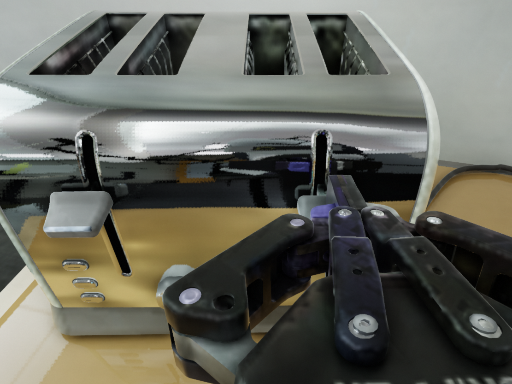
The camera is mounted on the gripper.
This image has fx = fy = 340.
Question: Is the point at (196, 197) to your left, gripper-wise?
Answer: yes

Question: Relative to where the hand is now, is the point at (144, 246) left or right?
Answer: Left, judging by the image.

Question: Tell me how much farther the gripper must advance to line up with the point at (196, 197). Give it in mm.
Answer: 13 millimetres forward.

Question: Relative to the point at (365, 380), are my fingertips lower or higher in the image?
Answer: The fingertips are higher in the image.

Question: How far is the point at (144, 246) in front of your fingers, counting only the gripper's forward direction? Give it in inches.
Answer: 0.7 inches forward.

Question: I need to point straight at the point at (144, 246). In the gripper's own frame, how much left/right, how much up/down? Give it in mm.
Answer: It's 112 millimetres left and 45 millimetres down.

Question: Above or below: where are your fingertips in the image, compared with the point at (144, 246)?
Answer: In the image, the fingertips are above the point at (144, 246).

